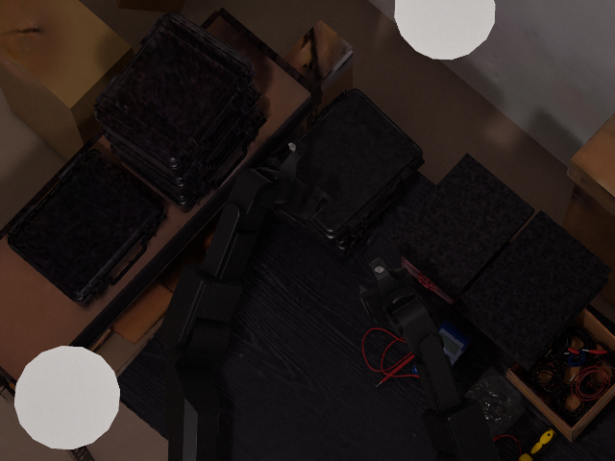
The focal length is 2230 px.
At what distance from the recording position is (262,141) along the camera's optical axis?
4736 millimetres

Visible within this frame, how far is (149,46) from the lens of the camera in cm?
440.5

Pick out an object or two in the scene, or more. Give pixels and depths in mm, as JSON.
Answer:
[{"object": "black case", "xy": [93, 209], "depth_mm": 4574}, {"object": "open box", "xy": [512, 374], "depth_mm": 4545}, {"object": "black foam sheet", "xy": [449, 230], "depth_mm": 4581}]

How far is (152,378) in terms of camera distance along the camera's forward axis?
4680 mm

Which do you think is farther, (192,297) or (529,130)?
(529,130)

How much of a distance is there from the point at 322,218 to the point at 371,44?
127.5 centimetres

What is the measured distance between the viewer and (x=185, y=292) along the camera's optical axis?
4.329 meters

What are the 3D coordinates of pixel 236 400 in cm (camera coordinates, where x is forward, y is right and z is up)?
(466.3, -14.8, -35.5)

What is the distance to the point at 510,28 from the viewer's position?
5115 millimetres

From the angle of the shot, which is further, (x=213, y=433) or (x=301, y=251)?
(x=301, y=251)

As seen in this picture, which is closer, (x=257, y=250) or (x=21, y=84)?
(x=257, y=250)

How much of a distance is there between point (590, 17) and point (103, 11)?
1.529m

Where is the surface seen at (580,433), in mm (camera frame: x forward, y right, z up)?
(4626, 567, -422)

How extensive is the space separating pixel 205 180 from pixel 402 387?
599mm

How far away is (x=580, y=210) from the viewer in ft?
16.707

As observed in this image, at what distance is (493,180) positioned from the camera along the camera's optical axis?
4609 mm

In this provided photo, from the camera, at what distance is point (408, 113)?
564.1 cm

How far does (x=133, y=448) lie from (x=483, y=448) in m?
1.374
